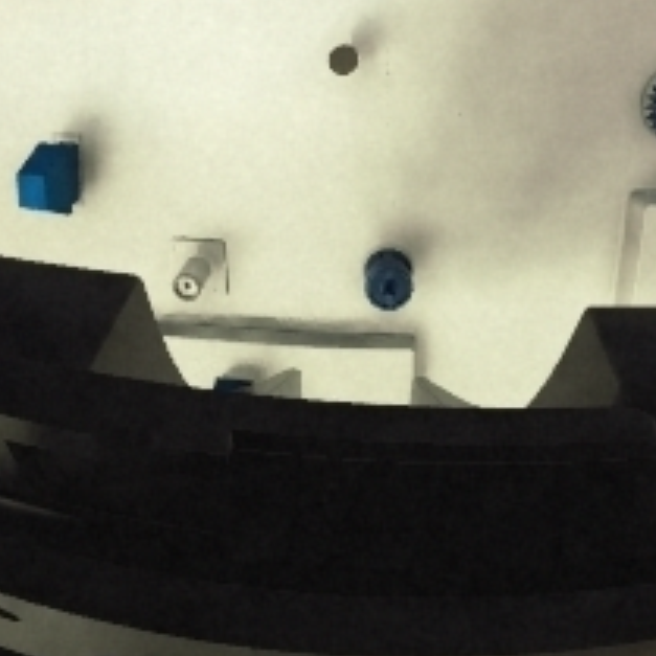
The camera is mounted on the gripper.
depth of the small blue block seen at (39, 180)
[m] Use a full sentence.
The z-distance from the camera to the small blue block seen at (39, 180) is 0.163 m.
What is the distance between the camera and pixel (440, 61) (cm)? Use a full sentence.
Seen from the camera, pixel (440, 61) lies at a depth of 16.6 cm.
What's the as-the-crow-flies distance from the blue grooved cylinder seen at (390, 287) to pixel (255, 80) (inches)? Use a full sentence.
From the blue grooved cylinder seen at (390, 287) to pixel (255, 80) it is 2.7 in.
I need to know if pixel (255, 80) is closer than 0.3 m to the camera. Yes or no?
yes
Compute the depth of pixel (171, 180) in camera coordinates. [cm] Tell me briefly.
In camera coordinates, pixel (171, 180) has a depth of 18.6 cm.
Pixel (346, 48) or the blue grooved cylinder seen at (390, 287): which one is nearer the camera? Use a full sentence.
In the depth comparison of pixel (346, 48) and the blue grooved cylinder seen at (390, 287), the closer one is pixel (346, 48).
